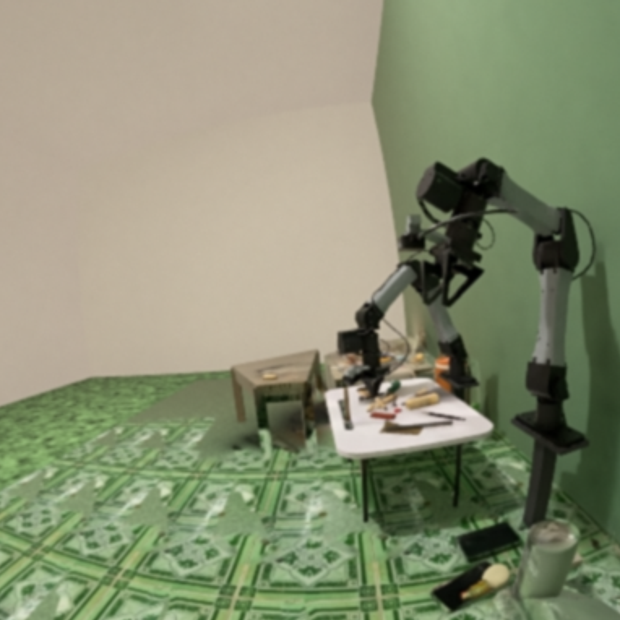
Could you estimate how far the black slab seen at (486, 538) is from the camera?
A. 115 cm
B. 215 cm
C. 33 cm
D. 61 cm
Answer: D
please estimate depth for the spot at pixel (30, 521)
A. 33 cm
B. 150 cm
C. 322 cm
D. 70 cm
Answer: D
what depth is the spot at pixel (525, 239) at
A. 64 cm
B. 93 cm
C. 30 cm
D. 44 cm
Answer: B
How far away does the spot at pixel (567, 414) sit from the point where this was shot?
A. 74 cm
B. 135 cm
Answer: A
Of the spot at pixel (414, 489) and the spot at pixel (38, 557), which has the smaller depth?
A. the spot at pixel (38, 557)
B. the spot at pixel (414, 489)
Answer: A
